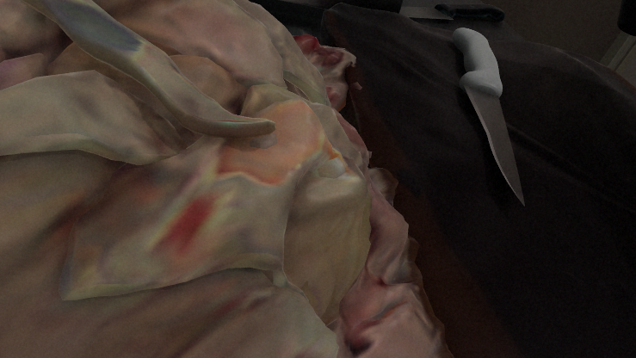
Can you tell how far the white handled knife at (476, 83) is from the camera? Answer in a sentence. That's 361 mm.
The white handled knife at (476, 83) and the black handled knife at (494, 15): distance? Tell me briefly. Close to 407 mm.
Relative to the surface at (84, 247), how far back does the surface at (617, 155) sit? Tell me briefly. by 248 mm
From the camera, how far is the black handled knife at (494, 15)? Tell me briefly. About 695 mm from the camera.
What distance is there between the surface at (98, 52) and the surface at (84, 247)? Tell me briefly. Roughly 49 mm in a straight line.
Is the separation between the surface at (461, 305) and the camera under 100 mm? No
